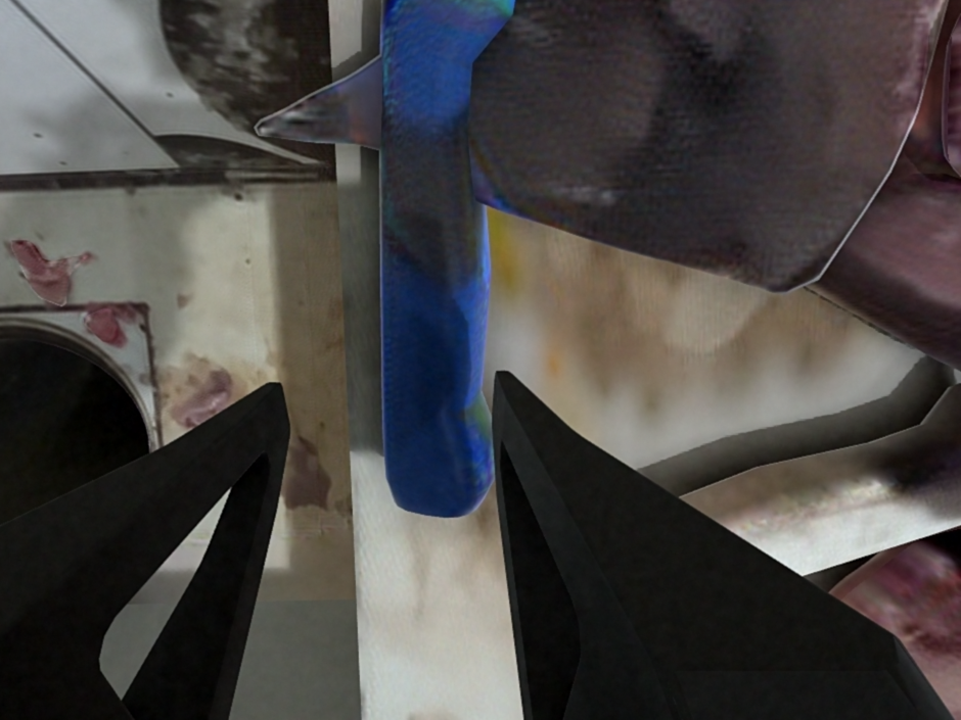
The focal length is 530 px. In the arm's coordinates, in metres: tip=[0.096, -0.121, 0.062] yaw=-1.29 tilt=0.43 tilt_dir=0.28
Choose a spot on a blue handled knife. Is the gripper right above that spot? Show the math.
Blue handled knife: pixel (464, 6)
Where the gripper would land: (395, 381)
Error right in the picture ≈ 0.017 m
Error up in the picture ≈ 0.083 m
Picture right, in the arm's axes = (cos(yaw), sin(yaw)) = (cos(-1.29), sin(-1.29)) = (0.277, -0.961)
Picture up, in the arm's axes = (-sin(yaw), cos(yaw)) = (0.961, 0.277)
Move = error right · picture right + error up · picture up = 0.017 · (0.277, -0.961) + 0.083 · (0.961, 0.277) = (0.084, 0.007) m
Goal = tip + move = (0.096, -0.121) + (0.084, 0.007) = (0.180, -0.114) m
Distance to move = √(0.084² + 0.007²) = 0.084 m
Lined up (within 0.02 m)? 0.084 ≥ 0.02, so no
